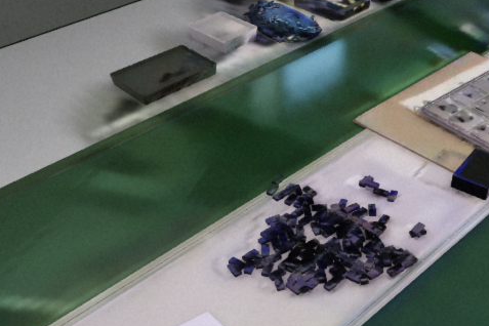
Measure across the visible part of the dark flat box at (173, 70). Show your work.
True size ≈ 25.6 cm
Edge pixels: (123, 91), (206, 57)
Size in pixels = √((206 - 123)² + (91 - 57)²) = 90 px
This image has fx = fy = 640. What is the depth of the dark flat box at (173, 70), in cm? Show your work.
Distance from the camera = focal length · true size / size in pixels = 640 · 25.6 / 90 = 182.0 cm
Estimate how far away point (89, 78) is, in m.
1.78
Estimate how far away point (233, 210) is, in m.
1.36
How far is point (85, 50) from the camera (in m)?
1.90
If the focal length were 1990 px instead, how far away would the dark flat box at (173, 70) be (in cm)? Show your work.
Distance from the camera = focal length · true size / size in pixels = 1990 · 25.6 / 90 = 566.0 cm
